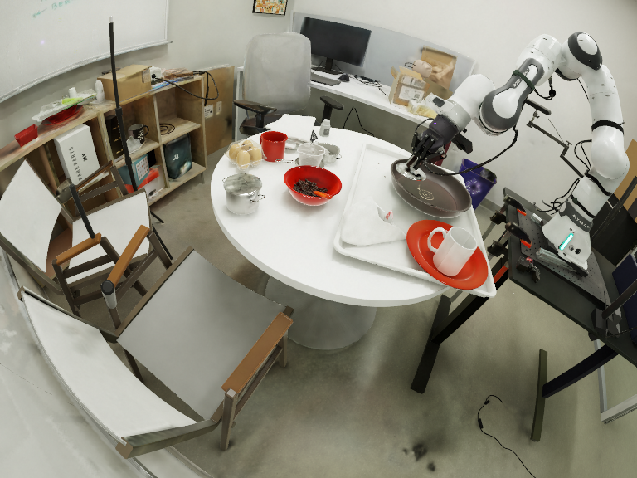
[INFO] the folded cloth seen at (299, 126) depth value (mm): 981
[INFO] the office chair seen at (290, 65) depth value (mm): 1644
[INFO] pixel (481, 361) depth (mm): 1244
